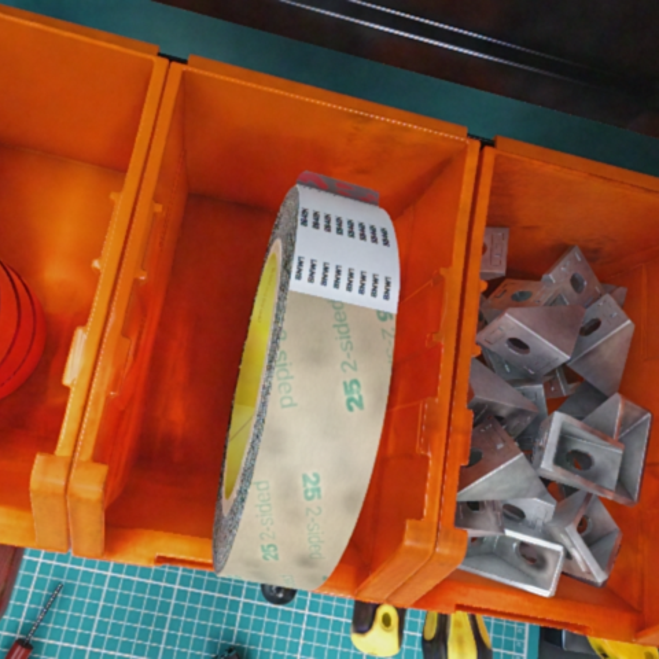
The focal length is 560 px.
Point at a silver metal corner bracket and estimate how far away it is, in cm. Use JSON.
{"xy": [496, 556], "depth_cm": 21.8}
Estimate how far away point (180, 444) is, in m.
0.225
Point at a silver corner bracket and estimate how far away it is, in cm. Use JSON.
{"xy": [516, 328], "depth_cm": 20.6}
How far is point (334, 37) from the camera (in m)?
0.162
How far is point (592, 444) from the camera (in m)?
0.206
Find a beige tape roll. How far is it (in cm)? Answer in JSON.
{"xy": [316, 435], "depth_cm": 12.0}
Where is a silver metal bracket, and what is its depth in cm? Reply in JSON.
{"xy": [600, 556], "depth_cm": 19.7}
